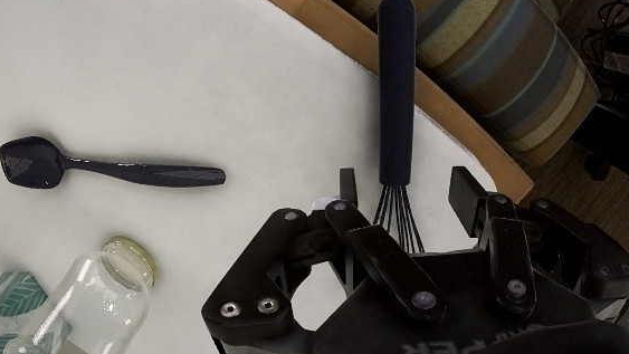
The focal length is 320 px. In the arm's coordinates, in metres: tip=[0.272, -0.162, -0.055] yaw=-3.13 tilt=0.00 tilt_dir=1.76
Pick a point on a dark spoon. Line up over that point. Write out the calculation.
Dark spoon: at (27, 153)
Where the gripper would land: (393, 158)
Error right in the picture ≈ -0.339 m
Error up in the picture ≈ 0.008 m
Picture right, in the arm's axes = (cos(yaw), sin(yaw)) = (cos(-3.13), sin(-3.13)) = (-1.000, -0.012)
Picture up, in the arm's axes = (-sin(yaw), cos(yaw)) = (0.012, -1.000)
Move = error right × picture right + error up × picture up = -0.339 × (-1.000, -0.012) + 0.008 × (0.012, -1.000) = (0.339, -0.004) m
New position = tip + move = (0.272, -0.162) + (0.339, -0.004) = (0.611, -0.166) m
Distance to move = √(0.339² + (-0.004)²) = 0.339 m
Lined up to begin with (within 0.02 m)? 0.339 ≥ 0.02, so no
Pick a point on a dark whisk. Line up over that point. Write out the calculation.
Dark whisk: at (390, 26)
Where the gripper would land: (393, 158)
Error right in the picture ≈ -0.002 m
Error up in the picture ≈ 0.080 m
Picture right, in the arm's axes = (cos(yaw), sin(yaw)) = (cos(-3.13), sin(-3.13)) = (-1.000, -0.012)
Picture up, in the arm's axes = (-sin(yaw), cos(yaw)) = (0.012, -1.000)
Move = error right × picture right + error up × picture up = -0.002 × (-1.000, -0.012) + 0.080 × (0.012, -1.000) = (0.003, -0.080) m
New position = tip + move = (0.272, -0.162) + (0.003, -0.080) = (0.275, -0.242) m
Distance to move = √(0.003² + (-0.080)²) = 0.080 m
Lined up to begin with (within 0.02 m)? 0.080 ≥ 0.02, so no
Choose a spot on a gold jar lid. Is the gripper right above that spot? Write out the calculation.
Gold jar lid: at (123, 239)
Where the gripper would land: (393, 158)
Error right in the picture ≈ -0.239 m
Error up in the picture ≈ -0.085 m
Picture right, in the arm's axes = (cos(yaw), sin(yaw)) = (cos(-3.13), sin(-3.13)) = (-1.000, -0.012)
Picture up, in the arm's axes = (-sin(yaw), cos(yaw)) = (0.012, -1.000)
Move = error right × picture right + error up × picture up = -0.239 × (-1.000, -0.012) + (-0.085) × (0.012, -1.000) = (0.238, 0.088) m
New position = tip + move = (0.272, -0.162) + (0.238, 0.088) = (0.510, -0.074) m
Distance to move = √(0.238² + 0.088²) = 0.254 m
Lined up (within 0.02 m)? 0.254 ≥ 0.02, so no
